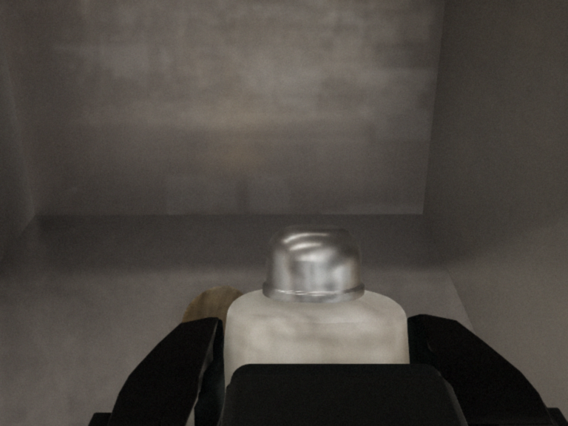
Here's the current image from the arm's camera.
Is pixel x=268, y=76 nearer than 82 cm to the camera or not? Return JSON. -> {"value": true}
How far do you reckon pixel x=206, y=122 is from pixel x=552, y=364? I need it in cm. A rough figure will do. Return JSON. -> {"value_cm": 23}
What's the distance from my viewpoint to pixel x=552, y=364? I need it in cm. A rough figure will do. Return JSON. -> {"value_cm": 21}
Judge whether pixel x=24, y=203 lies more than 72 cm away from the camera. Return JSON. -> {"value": false}
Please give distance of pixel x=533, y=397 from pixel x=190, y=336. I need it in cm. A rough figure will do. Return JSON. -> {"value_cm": 7}
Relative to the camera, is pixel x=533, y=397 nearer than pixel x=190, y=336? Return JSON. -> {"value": true}
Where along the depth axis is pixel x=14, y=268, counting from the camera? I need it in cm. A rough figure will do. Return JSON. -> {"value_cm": 34}
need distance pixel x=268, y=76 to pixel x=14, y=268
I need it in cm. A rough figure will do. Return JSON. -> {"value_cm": 17}
